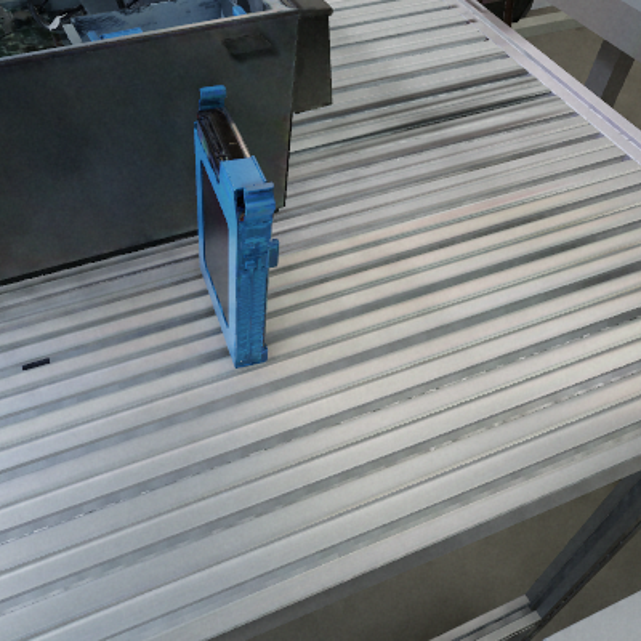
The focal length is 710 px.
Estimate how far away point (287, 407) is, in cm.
48.2
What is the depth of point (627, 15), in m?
0.947
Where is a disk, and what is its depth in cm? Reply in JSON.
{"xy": [244, 233], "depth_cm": 40.7}
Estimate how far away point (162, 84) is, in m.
0.474
